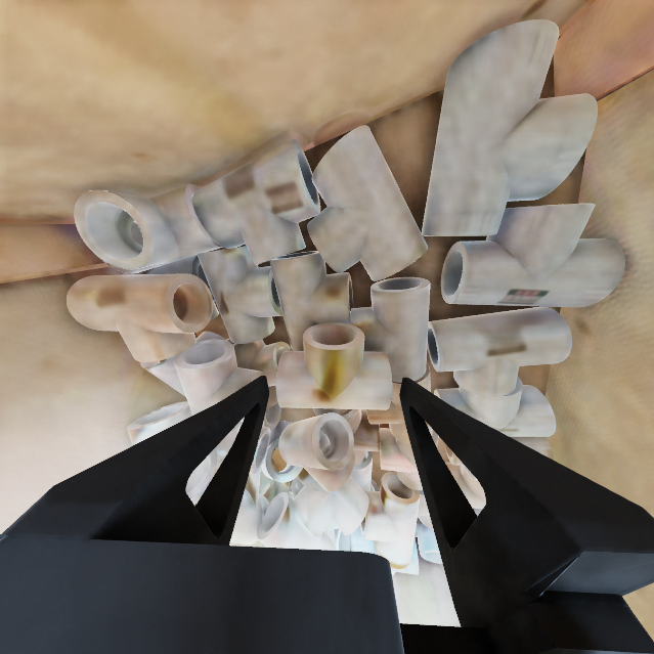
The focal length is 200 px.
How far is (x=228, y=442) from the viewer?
148 millimetres

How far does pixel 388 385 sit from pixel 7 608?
0.109 metres

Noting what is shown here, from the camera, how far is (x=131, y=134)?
2.61 inches

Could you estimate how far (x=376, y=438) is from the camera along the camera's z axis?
0.162 metres

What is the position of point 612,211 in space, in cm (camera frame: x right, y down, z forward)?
(12.6, -5.1, 8.9)

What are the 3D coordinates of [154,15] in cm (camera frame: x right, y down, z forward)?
(-3.4, -6.1, 4.0)

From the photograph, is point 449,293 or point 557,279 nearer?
point 557,279

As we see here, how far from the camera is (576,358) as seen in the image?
12.1 centimetres

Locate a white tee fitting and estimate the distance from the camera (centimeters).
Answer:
(315, 384), 10.6 centimeters

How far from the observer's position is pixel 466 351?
114 millimetres

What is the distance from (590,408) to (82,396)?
0.295m

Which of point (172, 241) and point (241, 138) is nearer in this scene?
point (241, 138)

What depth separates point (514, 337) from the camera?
10.8cm

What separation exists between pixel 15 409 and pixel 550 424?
288mm

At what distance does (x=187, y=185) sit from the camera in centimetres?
10.6

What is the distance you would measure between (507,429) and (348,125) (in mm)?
203

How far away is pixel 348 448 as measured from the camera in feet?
0.446

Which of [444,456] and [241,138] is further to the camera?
[444,456]
